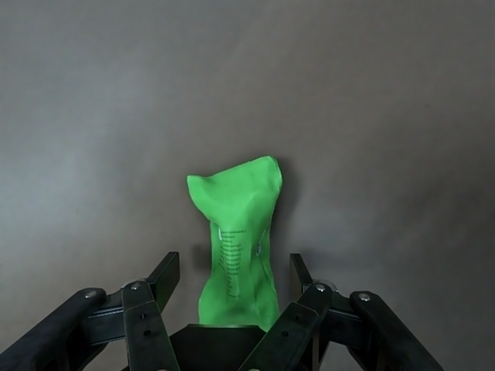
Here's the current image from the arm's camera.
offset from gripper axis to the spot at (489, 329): Right: 21 cm, down: 6 cm
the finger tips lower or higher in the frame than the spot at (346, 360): Higher
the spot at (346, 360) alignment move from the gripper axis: Right: 9 cm, down: 9 cm
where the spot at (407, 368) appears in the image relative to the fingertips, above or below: Below
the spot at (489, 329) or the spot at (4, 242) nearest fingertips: The spot at (4, 242)
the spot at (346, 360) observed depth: 18 cm
